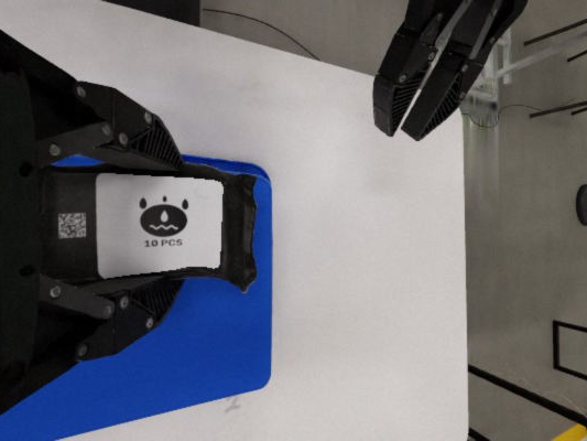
**Find how much deeper the black-framed furniture @ (543, 402) is than the spot at (428, 196) in this image. A rough figure will do. Write numbers in words.**
Twenty-seven inches.

**Tell me the distance from the viewpoint to the spot at (79, 159). A rough figure will do. Write numbers in words.**
Eight inches.

**Can you tell how far the spot at (262, 27) is from the camera? A rough figure will do. Write numbers in words.**
Forty-five inches.

